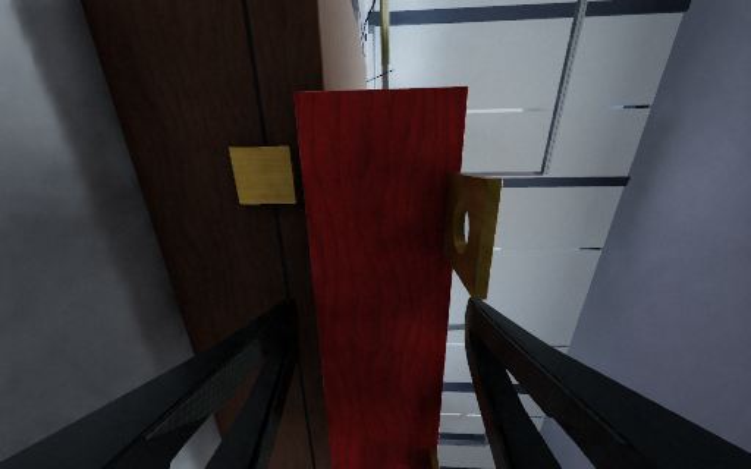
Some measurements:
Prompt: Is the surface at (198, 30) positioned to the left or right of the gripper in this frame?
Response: Left, no doubt.

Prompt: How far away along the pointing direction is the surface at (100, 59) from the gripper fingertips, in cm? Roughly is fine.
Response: 4cm ahead.

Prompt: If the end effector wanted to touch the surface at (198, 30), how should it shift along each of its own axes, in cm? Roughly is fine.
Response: It's 7cm left, 10cm up and 4cm forward in the gripper's frame.

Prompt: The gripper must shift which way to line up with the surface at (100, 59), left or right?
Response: That's left.

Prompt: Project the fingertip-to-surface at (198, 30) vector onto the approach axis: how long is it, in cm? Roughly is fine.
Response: About 4cm, forward only.

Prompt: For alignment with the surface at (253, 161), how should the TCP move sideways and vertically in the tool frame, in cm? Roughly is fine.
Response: Just 5cm left and 5cm up.

